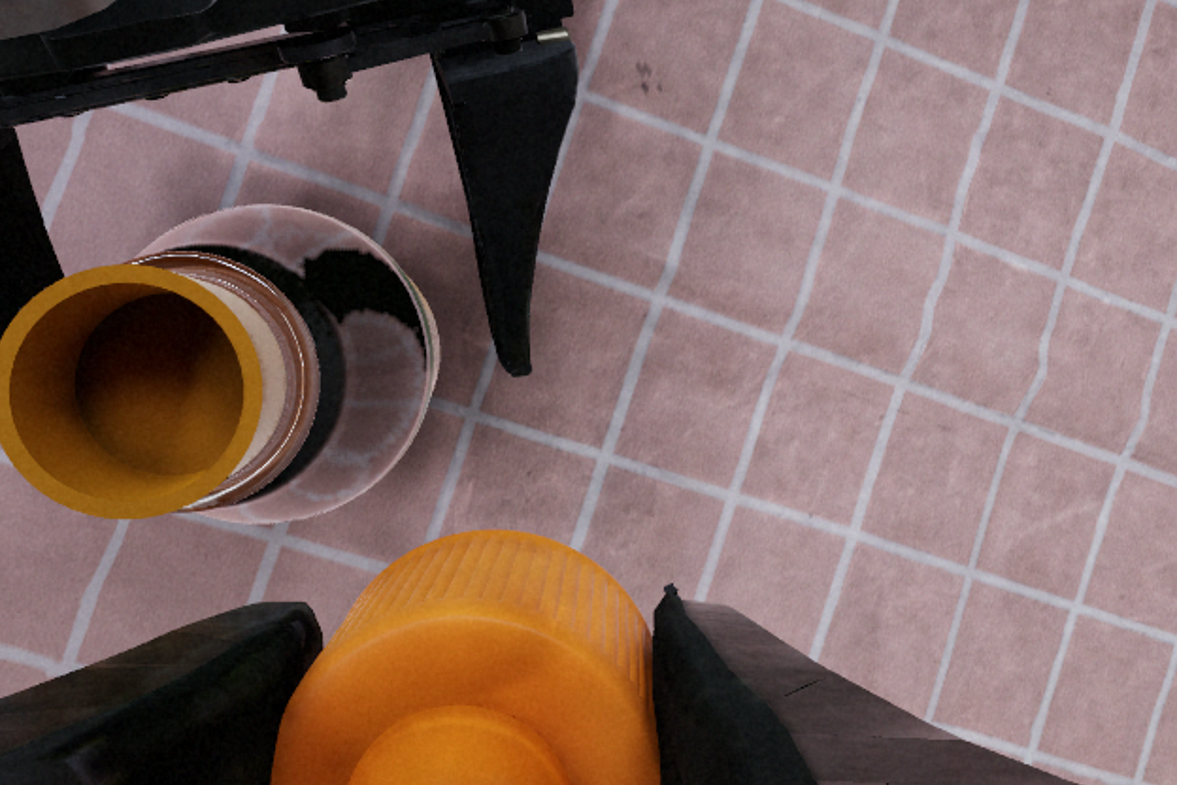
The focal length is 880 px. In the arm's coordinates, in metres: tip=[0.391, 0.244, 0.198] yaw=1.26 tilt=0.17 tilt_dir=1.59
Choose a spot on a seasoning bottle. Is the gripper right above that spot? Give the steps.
Seasoning bottle: at (302, 304)
Spot straight below the gripper: (468, 451)
Gap right in the picture ≈ -0.022 m
Gap up in the picture ≈ 0.037 m
Picture right, in the arm's axes = (cos(yaw), sin(yaw)) = (cos(1.26), sin(1.26)) = (0.306, 0.952)
Picture up, in the arm's axes = (-sin(yaw), cos(yaw)) = (-0.952, 0.306)
Move = gap right · picture right + gap up · picture up = -0.022 · (0.306, 0.952) + 0.037 · (-0.952, 0.306) = (-0.042, -0.010) m
New position = tip + move = (0.391, 0.244) + (-0.042, -0.010) = (0.349, 0.234) m
Distance to move = √((-0.042)² + (-0.010)²) = 0.043 m
Lined up (within 0.02 m)? 0.043 ≥ 0.02, so no
